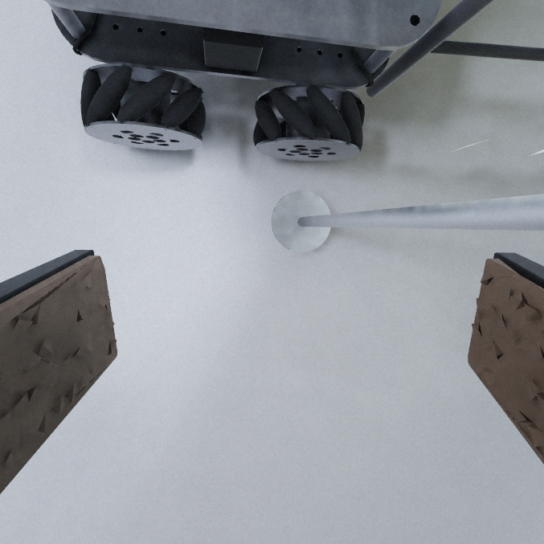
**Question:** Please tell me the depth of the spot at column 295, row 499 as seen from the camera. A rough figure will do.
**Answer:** In camera coordinates, the spot at column 295, row 499 has a depth of 0.83 m.

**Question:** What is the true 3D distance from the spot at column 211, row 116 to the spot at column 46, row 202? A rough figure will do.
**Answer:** The spot at column 211, row 116 and the spot at column 46, row 202 are 0.34 m apart.

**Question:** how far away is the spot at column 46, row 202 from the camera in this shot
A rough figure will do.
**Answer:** The camera's distance to the spot at column 46, row 202 comes out to 0.69 m.

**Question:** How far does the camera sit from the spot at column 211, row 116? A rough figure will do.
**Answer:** The spot at column 211, row 116 has a depth from the camera of 0.71 m.

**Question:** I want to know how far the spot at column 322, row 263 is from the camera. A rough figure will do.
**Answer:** From where the picture was taken, the spot at column 322, row 263 is about 0.78 m away.

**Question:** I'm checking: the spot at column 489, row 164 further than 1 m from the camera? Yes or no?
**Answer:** no

